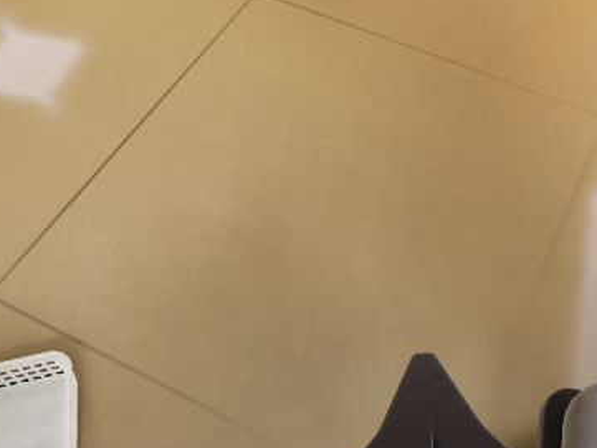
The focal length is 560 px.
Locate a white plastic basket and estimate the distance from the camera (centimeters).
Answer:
(20, 425), 68.7 centimeters

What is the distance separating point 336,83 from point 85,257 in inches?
16.42

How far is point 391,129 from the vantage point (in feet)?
2.66

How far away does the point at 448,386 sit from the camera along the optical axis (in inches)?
3.49

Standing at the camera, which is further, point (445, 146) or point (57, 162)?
point (57, 162)

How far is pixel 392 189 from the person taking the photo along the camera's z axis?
2.490 ft

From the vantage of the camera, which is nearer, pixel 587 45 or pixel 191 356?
pixel 191 356

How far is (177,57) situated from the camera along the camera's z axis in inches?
37.18

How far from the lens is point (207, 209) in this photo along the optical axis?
0.79 meters

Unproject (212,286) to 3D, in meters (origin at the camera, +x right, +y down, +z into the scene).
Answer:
(-0.099, 0.079, 0.733)

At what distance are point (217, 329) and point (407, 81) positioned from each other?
452 mm

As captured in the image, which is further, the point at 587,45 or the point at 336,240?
the point at 587,45

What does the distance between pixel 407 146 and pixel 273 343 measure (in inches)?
12.95

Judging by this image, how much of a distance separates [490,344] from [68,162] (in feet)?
2.04

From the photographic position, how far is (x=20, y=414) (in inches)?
27.32

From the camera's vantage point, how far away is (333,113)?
842 mm

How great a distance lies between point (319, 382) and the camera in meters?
0.65

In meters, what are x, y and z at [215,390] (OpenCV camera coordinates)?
(-0.089, 0.191, 0.665)
